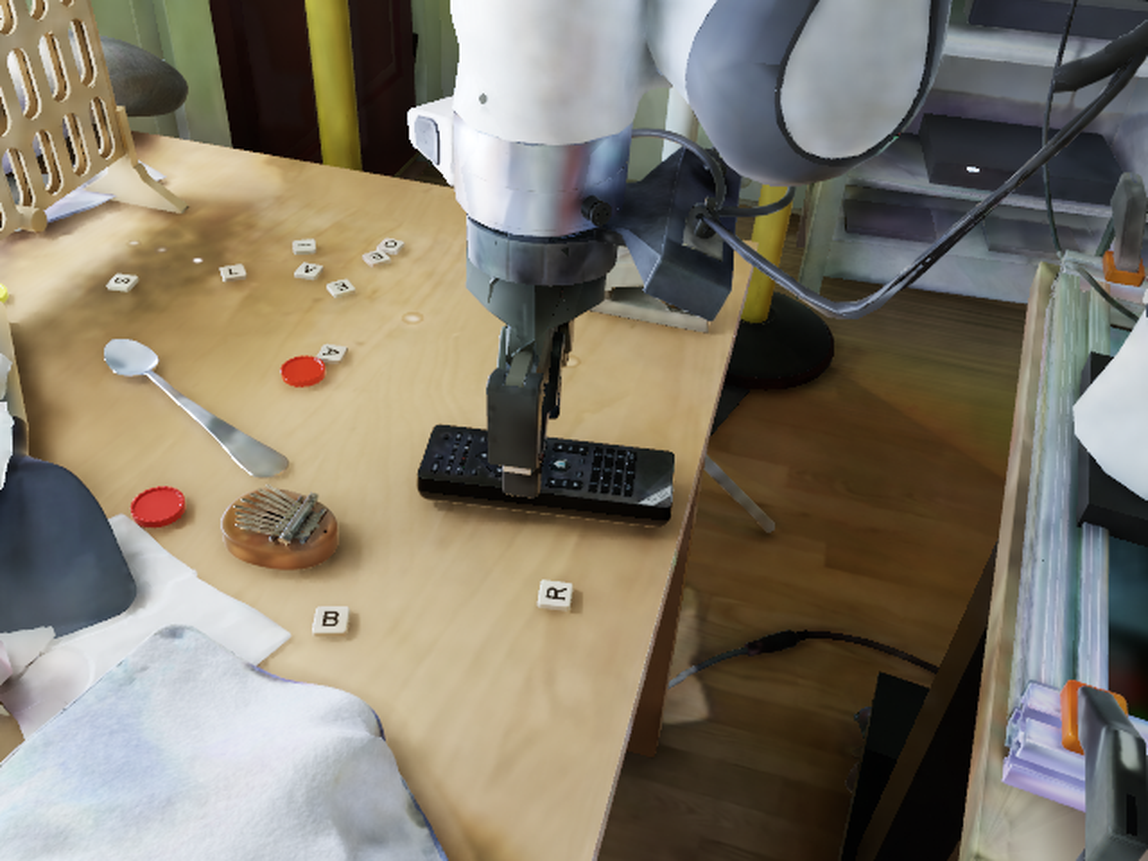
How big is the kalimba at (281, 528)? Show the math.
Real span ≈ 7.0 cm
Endpoints: (222, 518), (338, 538)
Apparent span = sqrt((338 - 222)^2 + (538 - 518)^2) = 118 px
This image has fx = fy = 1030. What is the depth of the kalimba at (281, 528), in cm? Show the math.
Depth = focal length * real span / apparent span = 1030 * 7.0 / 118 = 61.1 cm
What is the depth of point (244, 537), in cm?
60.0
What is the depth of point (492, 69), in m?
0.449
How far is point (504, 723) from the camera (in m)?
0.532
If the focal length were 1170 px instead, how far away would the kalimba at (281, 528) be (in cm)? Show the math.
Depth = focal length * real span / apparent span = 1170 * 7.0 / 118 = 69.4 cm
